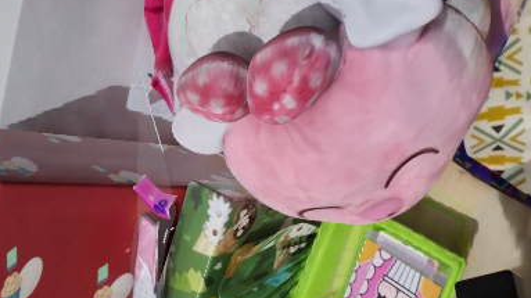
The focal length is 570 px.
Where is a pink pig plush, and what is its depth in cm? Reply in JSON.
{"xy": [369, 112], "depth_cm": 40.8}
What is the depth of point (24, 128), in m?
0.495
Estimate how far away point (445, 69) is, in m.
0.428
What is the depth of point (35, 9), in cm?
47.3
